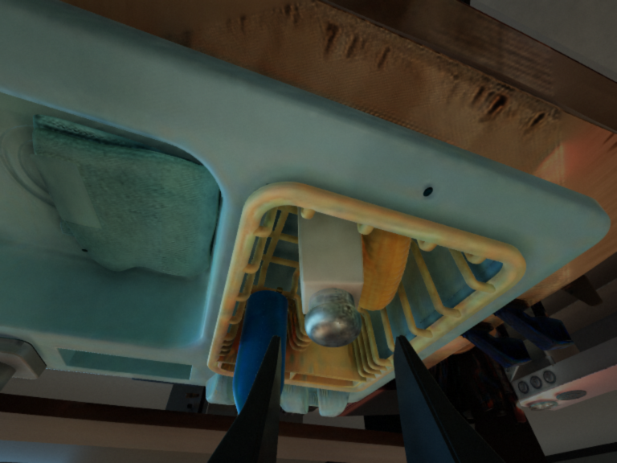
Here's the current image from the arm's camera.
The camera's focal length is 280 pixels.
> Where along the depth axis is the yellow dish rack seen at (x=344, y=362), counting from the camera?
8.9 inches.
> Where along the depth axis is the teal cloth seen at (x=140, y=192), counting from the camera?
6.5 inches.
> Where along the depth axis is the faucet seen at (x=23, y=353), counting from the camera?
7.5 inches.
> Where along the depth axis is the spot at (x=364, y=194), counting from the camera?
4.3 inches.
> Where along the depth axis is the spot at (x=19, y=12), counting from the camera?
2.8 inches.
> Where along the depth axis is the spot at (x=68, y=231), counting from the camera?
7.9 inches.
